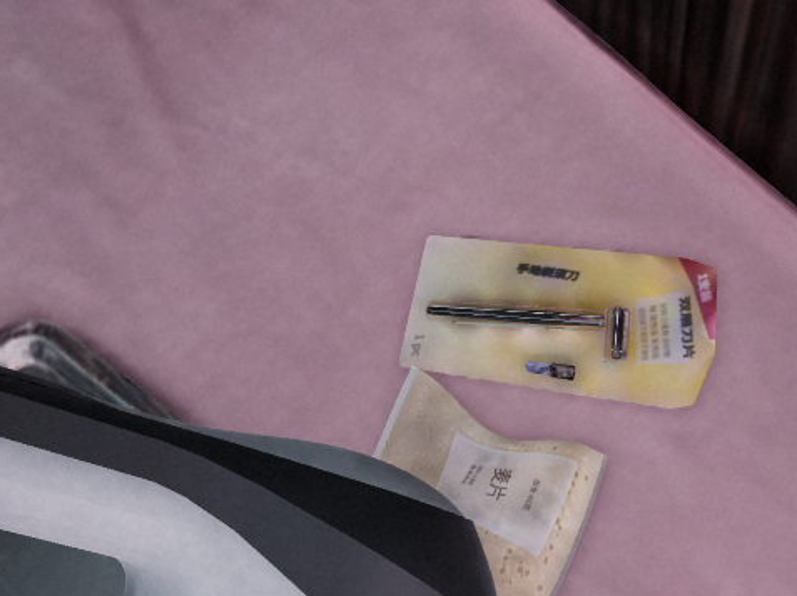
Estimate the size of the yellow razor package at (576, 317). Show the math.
True size ≈ 19.0 cm
Edge pixels: (414, 292), (714, 339)
Size in pixels = √((714 − 414)² + (339 − 292)²) = 304 px
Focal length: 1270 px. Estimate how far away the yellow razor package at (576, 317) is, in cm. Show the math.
Distance = focal length × true size ÷ size in pixels = 1270 × 19.0 ÷ 304 = 79.4 cm
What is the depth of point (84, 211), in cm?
84.8
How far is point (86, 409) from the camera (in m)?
0.302
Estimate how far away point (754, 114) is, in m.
0.922
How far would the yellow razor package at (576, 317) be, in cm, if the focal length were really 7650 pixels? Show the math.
Distance = focal length × true size ÷ size in pixels = 7650 × 19.0 ÷ 304 = 478.1 cm
